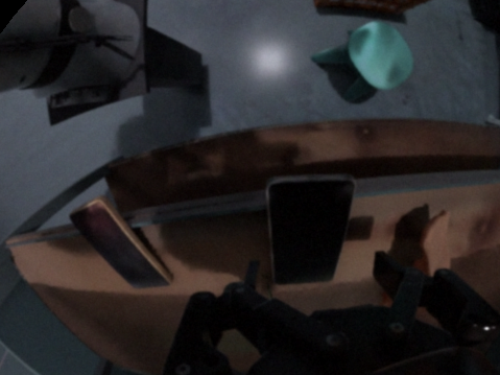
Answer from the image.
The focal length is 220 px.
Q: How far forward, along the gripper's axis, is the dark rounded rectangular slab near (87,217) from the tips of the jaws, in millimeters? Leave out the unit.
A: 20
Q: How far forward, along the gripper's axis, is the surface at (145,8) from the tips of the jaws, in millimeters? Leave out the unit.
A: 82
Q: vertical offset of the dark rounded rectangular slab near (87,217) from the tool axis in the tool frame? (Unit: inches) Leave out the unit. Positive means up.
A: 1
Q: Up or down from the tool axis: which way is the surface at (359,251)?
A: down
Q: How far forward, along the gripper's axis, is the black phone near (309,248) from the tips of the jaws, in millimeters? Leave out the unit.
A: 49
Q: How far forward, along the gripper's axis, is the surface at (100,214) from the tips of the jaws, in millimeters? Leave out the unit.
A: 19
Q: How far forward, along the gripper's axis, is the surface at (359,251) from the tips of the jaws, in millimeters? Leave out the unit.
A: 76
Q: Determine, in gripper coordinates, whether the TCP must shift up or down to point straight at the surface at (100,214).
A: up
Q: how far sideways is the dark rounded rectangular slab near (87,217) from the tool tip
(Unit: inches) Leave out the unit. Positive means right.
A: -9
